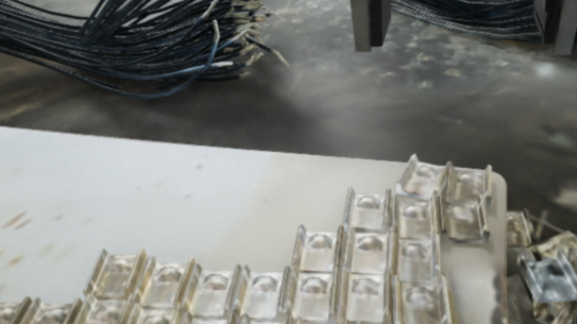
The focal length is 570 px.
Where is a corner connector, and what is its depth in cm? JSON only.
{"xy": [461, 187], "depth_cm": 17.1}
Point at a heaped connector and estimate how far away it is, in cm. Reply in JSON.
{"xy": [550, 284], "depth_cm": 16.2}
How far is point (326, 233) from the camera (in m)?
0.161
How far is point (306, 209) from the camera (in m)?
0.173
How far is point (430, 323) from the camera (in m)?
0.134
